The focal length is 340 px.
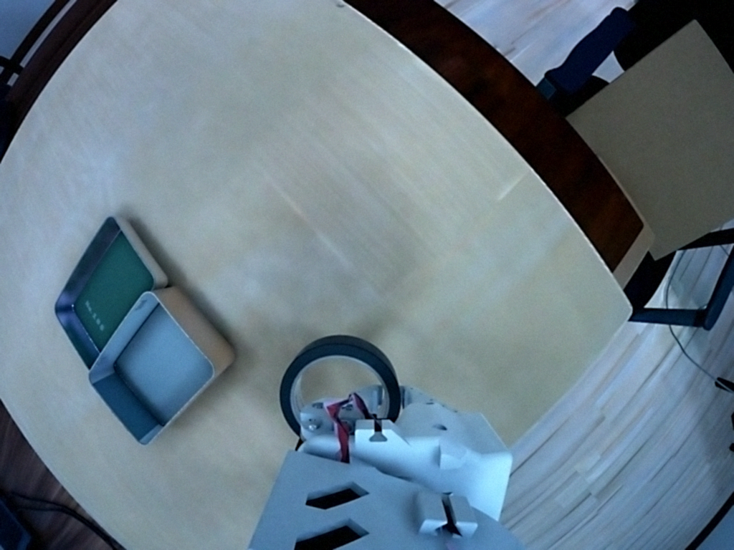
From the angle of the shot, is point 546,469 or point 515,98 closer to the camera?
point 515,98

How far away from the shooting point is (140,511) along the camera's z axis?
0.250m

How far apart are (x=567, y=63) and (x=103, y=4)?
0.619m

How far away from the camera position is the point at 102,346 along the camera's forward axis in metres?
0.234

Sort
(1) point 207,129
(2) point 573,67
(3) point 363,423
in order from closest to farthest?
(3) point 363,423 → (1) point 207,129 → (2) point 573,67

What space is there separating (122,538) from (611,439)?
1580 mm

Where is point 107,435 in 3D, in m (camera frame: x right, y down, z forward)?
(-0.257, 0.159, 0.244)

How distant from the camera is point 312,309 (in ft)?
0.779

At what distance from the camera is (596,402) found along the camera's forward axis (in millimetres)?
1043

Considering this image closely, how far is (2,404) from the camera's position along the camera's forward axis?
26.4 cm

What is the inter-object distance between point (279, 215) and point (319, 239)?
0.033 metres

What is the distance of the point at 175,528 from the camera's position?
0.824 feet

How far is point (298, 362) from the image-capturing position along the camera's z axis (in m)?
0.163

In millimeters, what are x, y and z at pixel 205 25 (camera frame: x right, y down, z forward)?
(-142, -220, 222)

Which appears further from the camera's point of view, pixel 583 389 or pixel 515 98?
pixel 583 389

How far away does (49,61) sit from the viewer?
0.778 feet

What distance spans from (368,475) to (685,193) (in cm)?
70.9

